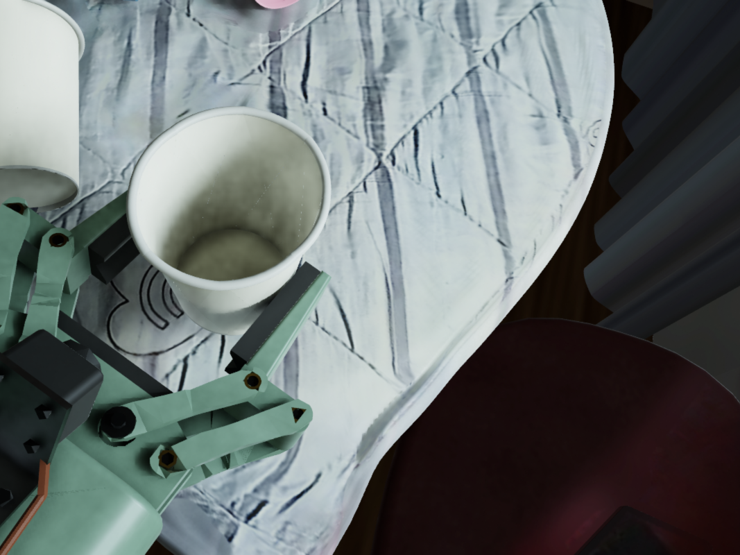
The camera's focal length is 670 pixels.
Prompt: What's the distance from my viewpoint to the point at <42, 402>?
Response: The estimated depth of the point at <42, 402> from the camera is 17.5 centimetres.

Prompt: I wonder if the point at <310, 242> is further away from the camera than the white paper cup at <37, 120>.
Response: No

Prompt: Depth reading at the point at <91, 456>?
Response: The camera sees the point at <91, 456> at a depth of 21.0 centimetres.

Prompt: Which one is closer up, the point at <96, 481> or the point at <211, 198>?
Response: Depth-wise, of the point at <96, 481> and the point at <211, 198>, the nearer is the point at <96, 481>.

